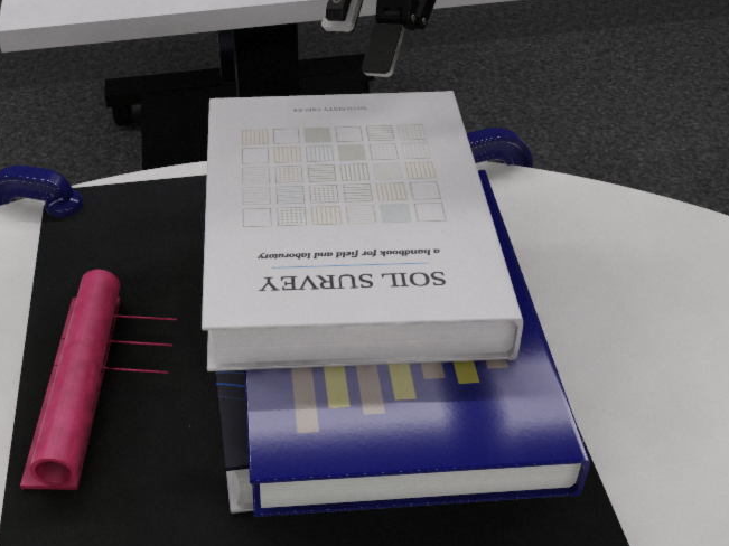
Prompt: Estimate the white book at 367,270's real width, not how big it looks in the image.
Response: 180 mm

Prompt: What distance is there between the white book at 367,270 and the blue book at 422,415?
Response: 92 mm

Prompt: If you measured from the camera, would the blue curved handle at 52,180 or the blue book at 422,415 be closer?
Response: The blue book

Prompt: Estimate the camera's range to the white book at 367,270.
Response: 590 mm

